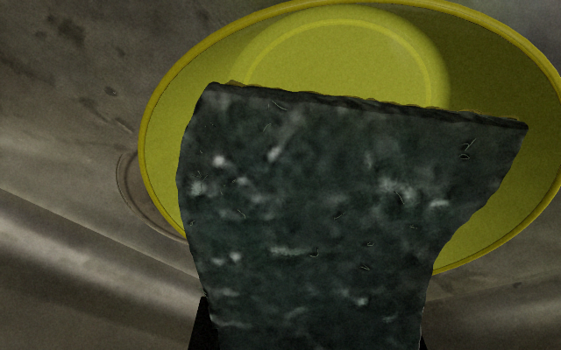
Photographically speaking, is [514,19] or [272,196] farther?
[514,19]

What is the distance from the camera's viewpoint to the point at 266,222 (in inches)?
2.91

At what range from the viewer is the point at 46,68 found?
0.461 feet

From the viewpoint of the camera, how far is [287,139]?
0.210 ft

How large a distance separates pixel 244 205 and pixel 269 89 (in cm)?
2.6

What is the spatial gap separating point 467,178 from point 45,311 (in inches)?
10.58

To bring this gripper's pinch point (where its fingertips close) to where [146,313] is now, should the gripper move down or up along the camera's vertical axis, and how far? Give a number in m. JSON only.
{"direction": "down", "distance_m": 0.070}

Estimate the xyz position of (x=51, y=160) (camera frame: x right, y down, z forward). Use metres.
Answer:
(-0.136, -0.009, 0.188)

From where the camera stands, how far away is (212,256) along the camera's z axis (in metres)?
0.08

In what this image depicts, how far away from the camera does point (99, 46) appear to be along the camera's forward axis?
0.13m

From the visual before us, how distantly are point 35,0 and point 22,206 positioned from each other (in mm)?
150

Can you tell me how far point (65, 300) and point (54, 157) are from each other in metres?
0.11

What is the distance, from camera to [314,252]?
7.5 centimetres

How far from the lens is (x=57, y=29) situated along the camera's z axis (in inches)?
4.98

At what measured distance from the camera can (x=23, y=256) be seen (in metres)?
0.22

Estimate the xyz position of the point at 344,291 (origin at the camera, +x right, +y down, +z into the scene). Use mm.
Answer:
(16, 29, 79)

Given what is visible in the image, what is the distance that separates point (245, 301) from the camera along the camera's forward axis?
8.6 cm

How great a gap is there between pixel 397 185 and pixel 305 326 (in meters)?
0.05

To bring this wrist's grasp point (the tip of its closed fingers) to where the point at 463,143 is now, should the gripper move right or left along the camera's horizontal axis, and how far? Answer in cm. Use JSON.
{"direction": "right", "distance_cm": 2.7}

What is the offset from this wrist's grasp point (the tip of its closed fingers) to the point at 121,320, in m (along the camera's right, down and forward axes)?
(-0.132, 0.069, 0.138)

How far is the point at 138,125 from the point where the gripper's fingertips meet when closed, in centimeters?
12.2

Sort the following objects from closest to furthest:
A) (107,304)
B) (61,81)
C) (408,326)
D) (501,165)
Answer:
(501,165)
(408,326)
(61,81)
(107,304)

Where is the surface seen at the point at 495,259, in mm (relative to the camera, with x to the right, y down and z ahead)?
(147, 58, 217)

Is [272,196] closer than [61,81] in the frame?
Yes

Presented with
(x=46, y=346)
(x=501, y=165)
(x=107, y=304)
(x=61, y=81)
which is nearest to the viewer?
(x=501, y=165)

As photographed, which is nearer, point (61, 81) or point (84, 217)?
point (61, 81)

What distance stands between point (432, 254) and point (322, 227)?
2.5 centimetres
